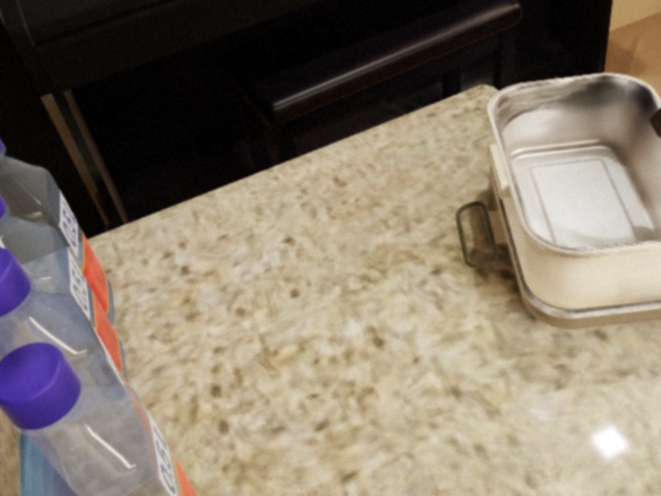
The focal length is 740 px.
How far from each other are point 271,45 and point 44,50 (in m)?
0.491

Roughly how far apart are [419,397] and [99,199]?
164.5 cm

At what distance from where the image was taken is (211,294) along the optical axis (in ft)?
1.847

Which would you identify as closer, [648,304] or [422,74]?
[648,304]

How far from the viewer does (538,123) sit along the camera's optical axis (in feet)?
1.911

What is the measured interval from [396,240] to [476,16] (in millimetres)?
1078

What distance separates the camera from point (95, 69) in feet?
4.269

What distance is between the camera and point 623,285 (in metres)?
0.457

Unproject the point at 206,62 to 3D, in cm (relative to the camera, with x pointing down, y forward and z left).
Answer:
(-44.2, 177.1, 29.6)

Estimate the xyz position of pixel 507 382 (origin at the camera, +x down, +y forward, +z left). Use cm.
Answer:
(8.5, 46.6, -11.2)

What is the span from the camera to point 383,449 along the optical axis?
0.447 meters

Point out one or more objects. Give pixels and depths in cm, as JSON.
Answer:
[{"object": "clear lid", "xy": [579, 319], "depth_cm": 47.5}, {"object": "piano bench", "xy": [324, 86], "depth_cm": 143.2}]

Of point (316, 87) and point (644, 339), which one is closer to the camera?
point (644, 339)

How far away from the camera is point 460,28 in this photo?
1496 mm

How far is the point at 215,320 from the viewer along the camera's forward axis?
0.543 m

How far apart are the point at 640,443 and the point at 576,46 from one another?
1.826 metres

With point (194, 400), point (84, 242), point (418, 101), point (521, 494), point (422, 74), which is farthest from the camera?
point (418, 101)

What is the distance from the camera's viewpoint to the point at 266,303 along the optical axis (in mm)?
547
